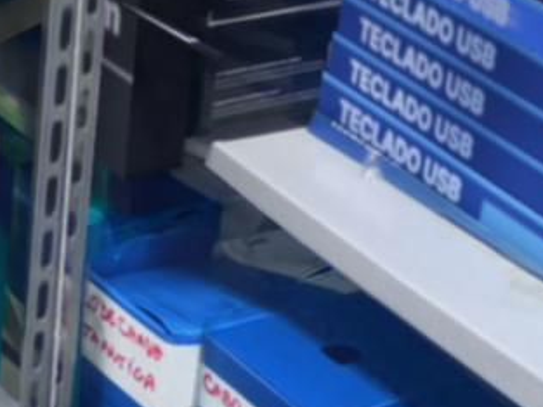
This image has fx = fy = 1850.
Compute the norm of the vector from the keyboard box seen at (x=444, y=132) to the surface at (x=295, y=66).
18 centimetres
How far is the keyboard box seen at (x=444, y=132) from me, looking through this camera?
125 centimetres
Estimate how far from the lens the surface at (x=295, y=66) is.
139 centimetres
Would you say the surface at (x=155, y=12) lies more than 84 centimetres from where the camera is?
Yes
